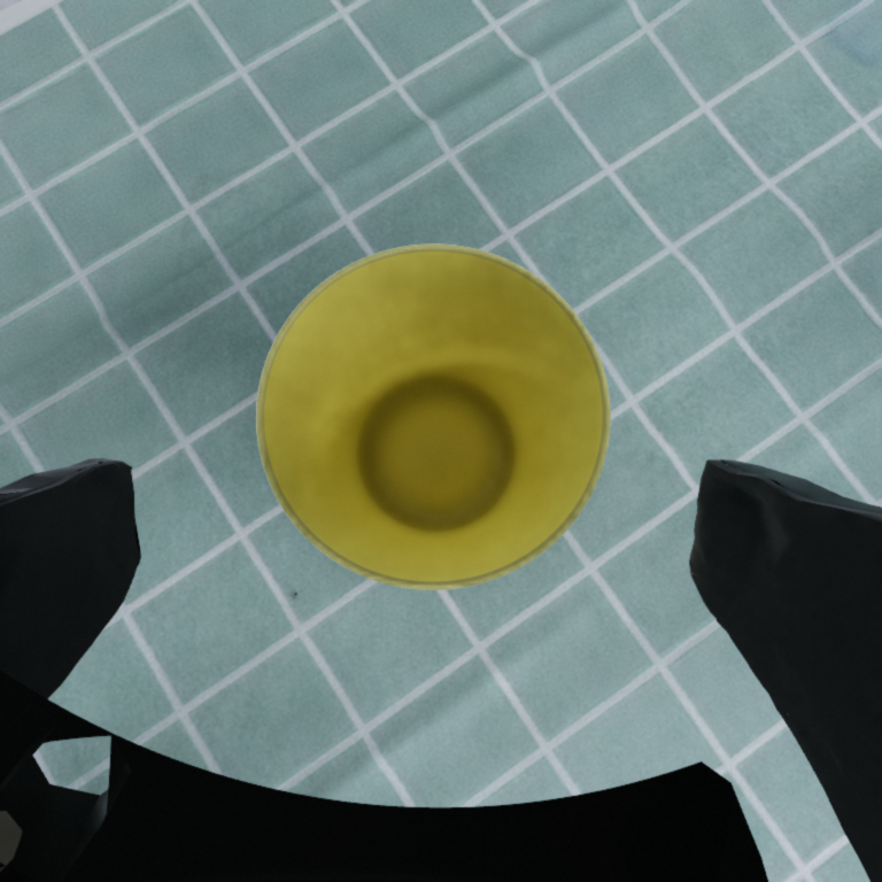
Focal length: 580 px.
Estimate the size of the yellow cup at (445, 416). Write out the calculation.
Real size ≈ 7.7 cm
Edges: (256, 416), (610, 416)
Apparent size = 610 − 256 = 354 px
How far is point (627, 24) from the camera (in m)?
0.228
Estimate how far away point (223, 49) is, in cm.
23.0
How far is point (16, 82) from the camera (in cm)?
22.8
